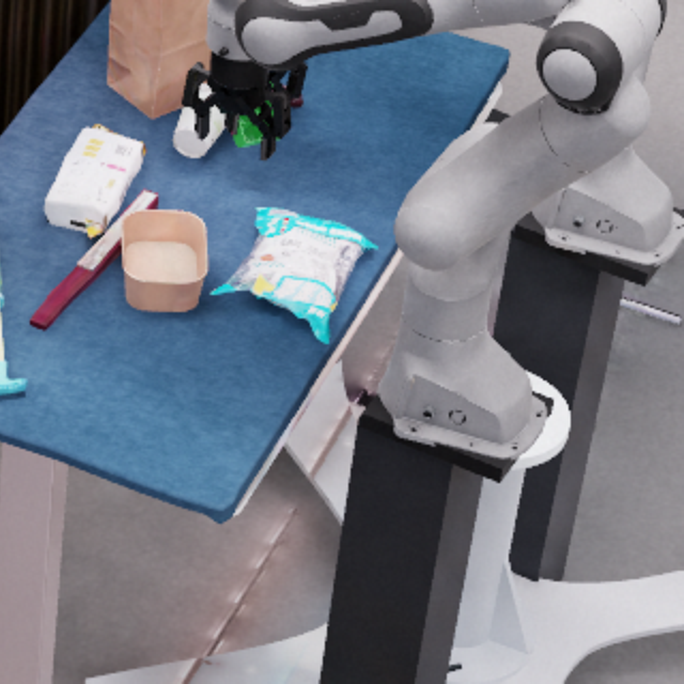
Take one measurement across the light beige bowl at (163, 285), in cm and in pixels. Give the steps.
True size ≈ 12.2 cm
Edge pixels: (122, 260), (207, 260)
Size in pixels = 207 − 122 = 85 px
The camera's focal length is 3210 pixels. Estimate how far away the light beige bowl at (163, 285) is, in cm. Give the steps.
Distance = focal length × true size ÷ size in pixels = 3210 × 12.2 ÷ 85 = 460.7 cm
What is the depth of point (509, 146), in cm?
391.3
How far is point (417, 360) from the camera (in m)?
4.15
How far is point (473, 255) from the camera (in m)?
4.09
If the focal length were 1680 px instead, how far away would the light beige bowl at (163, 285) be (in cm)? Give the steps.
Distance = focal length × true size ÷ size in pixels = 1680 × 12.2 ÷ 85 = 241.1 cm
